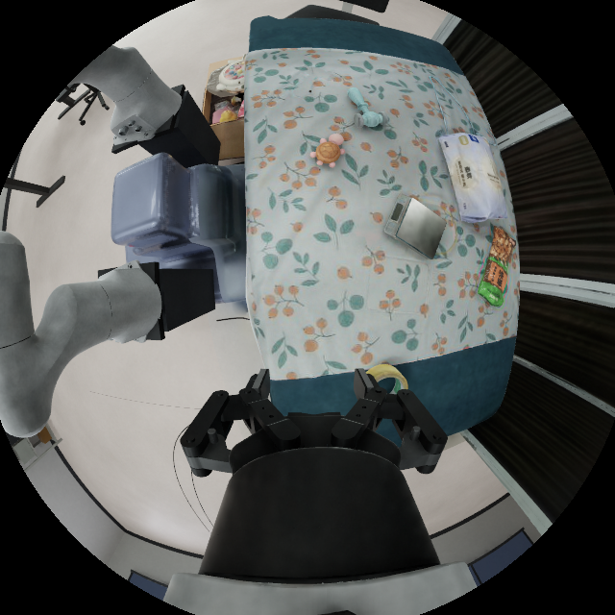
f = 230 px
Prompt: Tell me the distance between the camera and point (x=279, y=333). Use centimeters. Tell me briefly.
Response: Depth: 44 cm.

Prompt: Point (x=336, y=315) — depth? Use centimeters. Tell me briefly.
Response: Close to 44 cm.

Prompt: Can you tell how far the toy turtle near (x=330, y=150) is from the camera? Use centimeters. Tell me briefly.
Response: About 36 cm from the camera.

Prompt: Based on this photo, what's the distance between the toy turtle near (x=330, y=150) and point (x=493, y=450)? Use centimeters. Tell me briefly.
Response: Somewhere around 89 cm.

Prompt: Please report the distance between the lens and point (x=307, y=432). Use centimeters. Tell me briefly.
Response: Approximately 10 cm.

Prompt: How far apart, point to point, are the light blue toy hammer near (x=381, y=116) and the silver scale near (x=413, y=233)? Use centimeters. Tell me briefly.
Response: About 28 cm.

